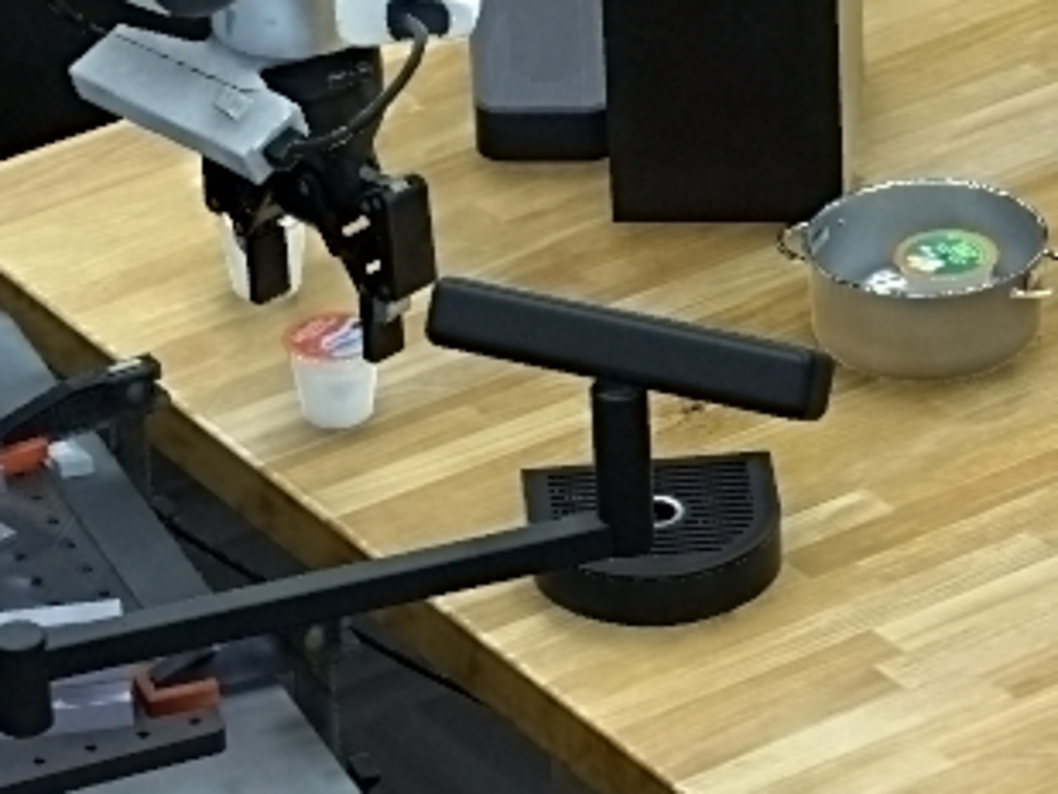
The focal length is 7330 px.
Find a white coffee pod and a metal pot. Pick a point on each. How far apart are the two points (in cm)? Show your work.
White coffee pod: pixel (320, 364), depth ~ 362.3 cm
Metal pot: pixel (847, 234), depth ~ 370.2 cm
Difference across the image ~ 27.8 cm
Depth difference = 370.2 - 362.3 = 7.9 cm
Distance = sqrt(difference across the image**2 + depth difference**2) = sqrt(27.8**2 + 7.9**2) = 28.9 cm
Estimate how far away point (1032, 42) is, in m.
3.943
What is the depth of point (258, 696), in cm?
341.5
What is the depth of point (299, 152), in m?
3.440
